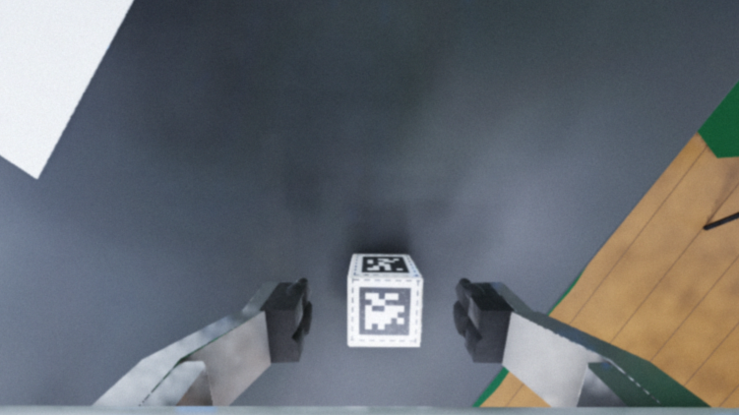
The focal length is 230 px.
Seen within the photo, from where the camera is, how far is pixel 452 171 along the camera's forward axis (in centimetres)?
11.3

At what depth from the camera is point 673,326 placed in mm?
918

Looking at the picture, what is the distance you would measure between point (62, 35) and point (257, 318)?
163 mm

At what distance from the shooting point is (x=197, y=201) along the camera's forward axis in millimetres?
114

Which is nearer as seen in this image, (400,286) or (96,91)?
(400,286)

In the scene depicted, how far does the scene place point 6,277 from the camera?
11.8cm

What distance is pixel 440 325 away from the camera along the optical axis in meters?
0.122

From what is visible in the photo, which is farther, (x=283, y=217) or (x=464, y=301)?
(x=283, y=217)

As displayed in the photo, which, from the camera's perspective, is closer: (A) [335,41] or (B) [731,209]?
(A) [335,41]

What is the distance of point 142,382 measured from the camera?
40 millimetres

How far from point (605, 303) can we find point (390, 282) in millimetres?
1283

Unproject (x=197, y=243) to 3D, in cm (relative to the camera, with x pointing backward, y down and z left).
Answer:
(-11.6, 1.9, 8.9)

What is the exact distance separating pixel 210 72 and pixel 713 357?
182.1cm

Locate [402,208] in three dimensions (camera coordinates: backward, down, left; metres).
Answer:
(-0.115, 0.001, -0.017)

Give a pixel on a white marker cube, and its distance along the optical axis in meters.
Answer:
(384, 295), 0.088 meters

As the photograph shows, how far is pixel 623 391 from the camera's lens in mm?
40

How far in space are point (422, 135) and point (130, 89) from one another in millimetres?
142

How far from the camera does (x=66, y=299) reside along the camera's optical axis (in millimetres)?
119
